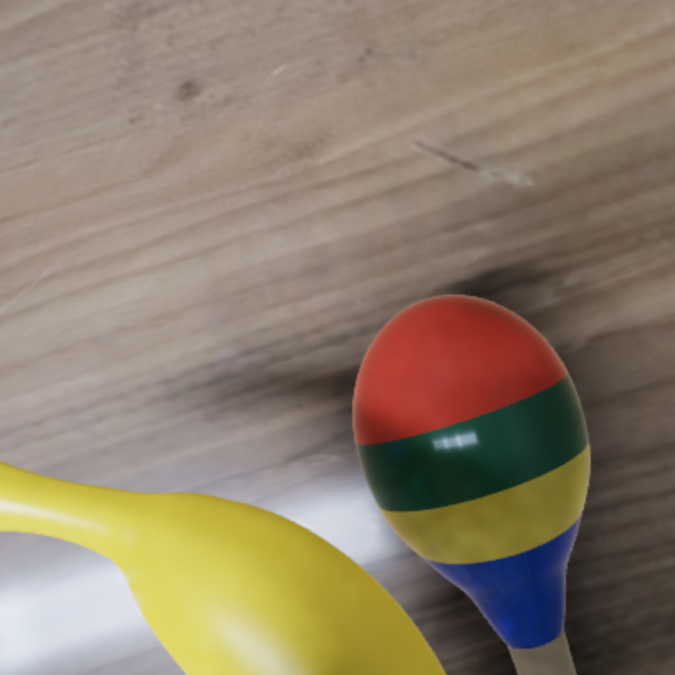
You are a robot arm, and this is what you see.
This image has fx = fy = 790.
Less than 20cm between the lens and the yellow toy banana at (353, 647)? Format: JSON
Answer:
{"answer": true}
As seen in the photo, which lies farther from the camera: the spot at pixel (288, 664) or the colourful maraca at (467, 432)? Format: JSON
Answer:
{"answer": "colourful maraca at (467, 432)"}
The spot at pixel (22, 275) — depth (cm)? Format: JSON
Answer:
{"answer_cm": 23.4}
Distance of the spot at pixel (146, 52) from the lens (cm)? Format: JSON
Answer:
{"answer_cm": 23.9}
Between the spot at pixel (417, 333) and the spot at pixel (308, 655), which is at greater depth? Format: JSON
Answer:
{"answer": "spot at pixel (417, 333)"}
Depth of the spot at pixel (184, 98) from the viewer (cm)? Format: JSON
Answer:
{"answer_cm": 23.8}
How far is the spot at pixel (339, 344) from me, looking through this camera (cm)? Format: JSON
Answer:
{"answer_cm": 23.0}
